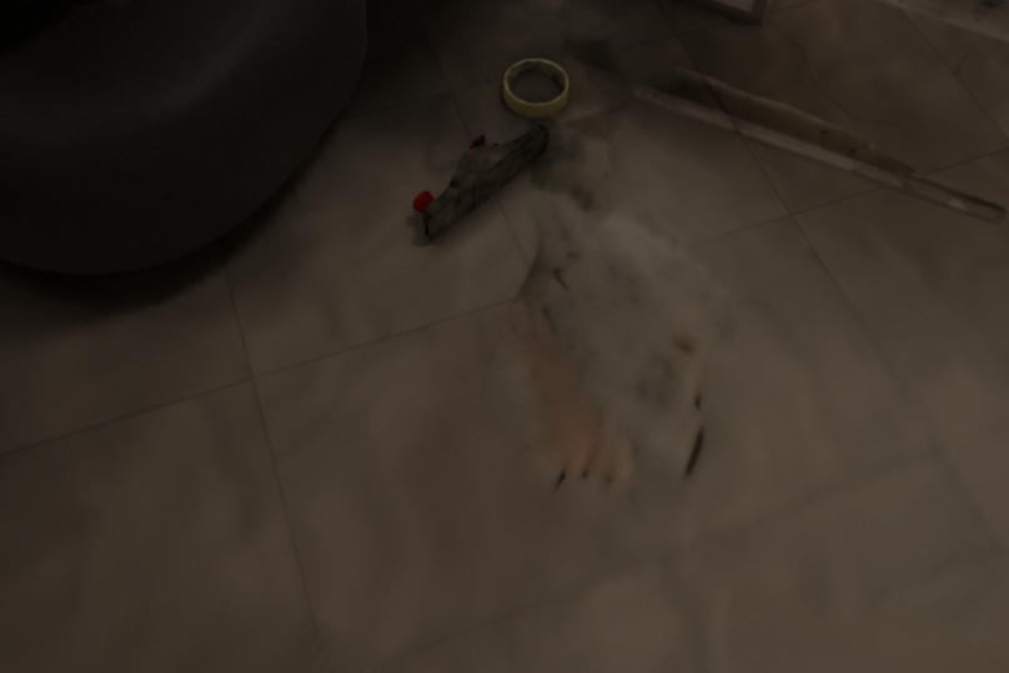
**Question:** is the cream tape roll thinner than 0.048m across
**Answer:** Nope

**Question:** From this vantage point, how far off is the grey hand plane @ <482, 169> (m)? Use a full sentence.
**Answer:** In camera coordinates, the grey hand plane @ <482, 169> has a depth of 1.28m.

**Question:** Find the distance between the cream tape roll @ <552, 71> and the grey hand plane @ <482, 169>. Answer in m. Reply in plain English.
**Answer:** Straight-line distance, the cream tape roll @ <552, 71> to the grey hand plane @ <482, 169>: 0.23m.

**Question:** What is the distance between the camera and the cream tape roll (m)? Use a full sentence.
**Answer:** From the lens, the cream tape roll is about 1.45m away.

